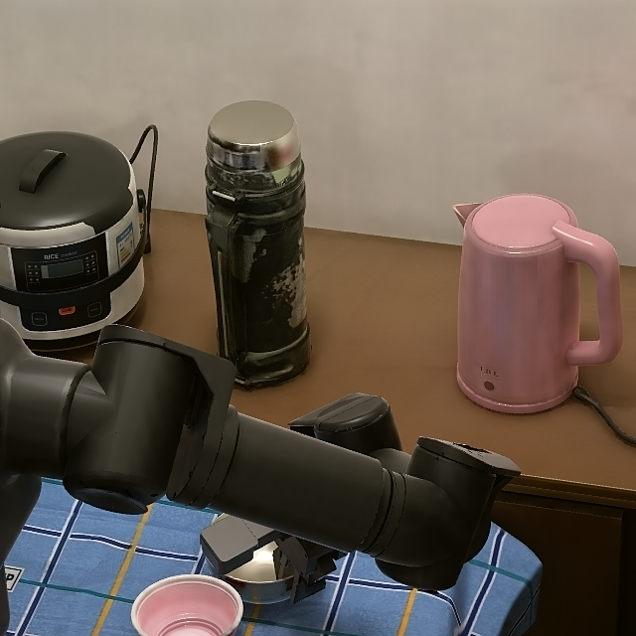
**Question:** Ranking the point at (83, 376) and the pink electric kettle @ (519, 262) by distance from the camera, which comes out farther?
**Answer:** the pink electric kettle @ (519, 262)

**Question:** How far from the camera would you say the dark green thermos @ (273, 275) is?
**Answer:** 2.9 m

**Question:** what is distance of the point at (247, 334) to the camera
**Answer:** 3.0 m

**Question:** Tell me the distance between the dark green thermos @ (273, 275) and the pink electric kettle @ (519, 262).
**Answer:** 0.3 m

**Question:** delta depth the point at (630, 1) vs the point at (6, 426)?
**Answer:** 0.8 m

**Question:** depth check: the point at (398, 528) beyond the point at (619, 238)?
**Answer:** no

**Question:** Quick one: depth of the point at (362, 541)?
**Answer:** 2.2 m

